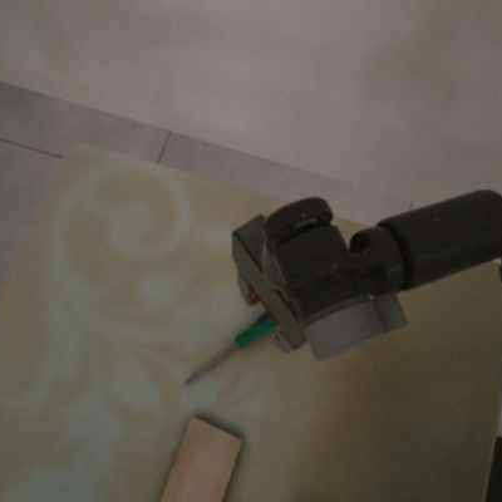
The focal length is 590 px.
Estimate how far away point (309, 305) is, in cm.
45.4
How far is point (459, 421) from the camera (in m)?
0.903
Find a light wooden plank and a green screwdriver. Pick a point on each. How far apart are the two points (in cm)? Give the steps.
Light wooden plank: pixel (190, 483), depth ≈ 83.7 cm
Green screwdriver: pixel (266, 320), depth ≈ 90.8 cm
Gap across the image ≈ 24.7 cm
Depth gap = 90.8 − 83.7 = 7.1 cm
Distance = √(gap across the image² + depth gap²) = √(24.7² + 7.1²) = 25.7 cm
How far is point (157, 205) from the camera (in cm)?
98.5
